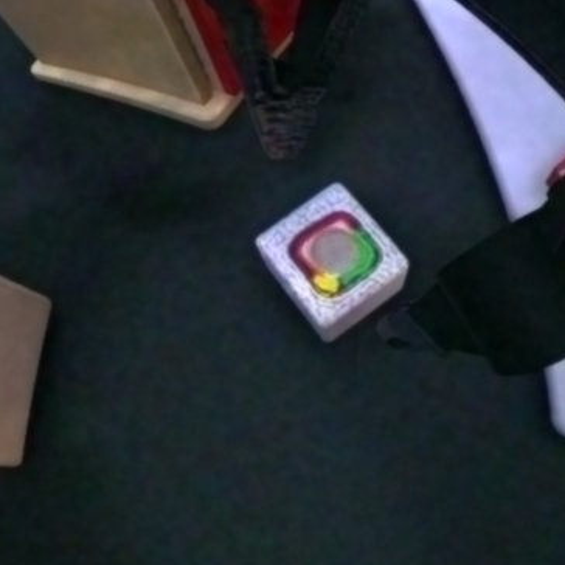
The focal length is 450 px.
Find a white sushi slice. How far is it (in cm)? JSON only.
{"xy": [351, 261], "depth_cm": 13.4}
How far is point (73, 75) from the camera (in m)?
0.210
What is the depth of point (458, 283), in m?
0.055
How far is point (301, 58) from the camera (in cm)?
11.5
